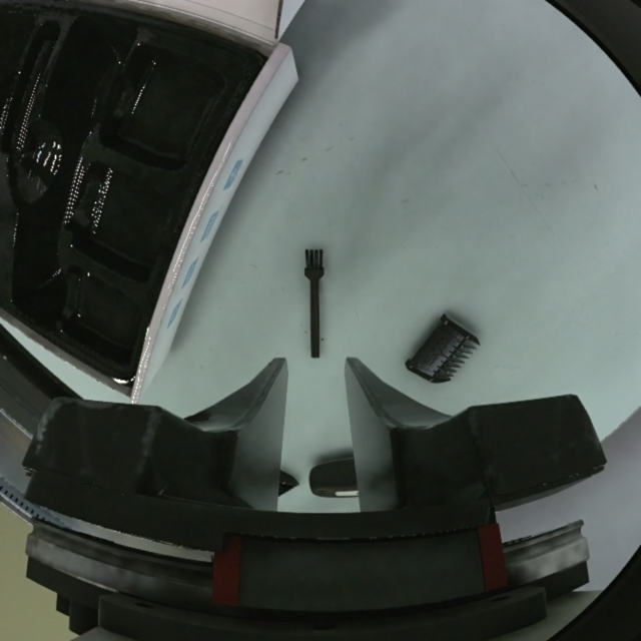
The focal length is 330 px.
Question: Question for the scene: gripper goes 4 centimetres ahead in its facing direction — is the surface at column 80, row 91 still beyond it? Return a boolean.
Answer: true

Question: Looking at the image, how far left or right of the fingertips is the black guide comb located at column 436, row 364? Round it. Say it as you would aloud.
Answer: right nine centimetres

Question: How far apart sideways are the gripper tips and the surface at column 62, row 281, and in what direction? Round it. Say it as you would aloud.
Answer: left nineteen centimetres

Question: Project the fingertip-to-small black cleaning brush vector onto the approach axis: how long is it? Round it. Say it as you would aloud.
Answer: seven centimetres

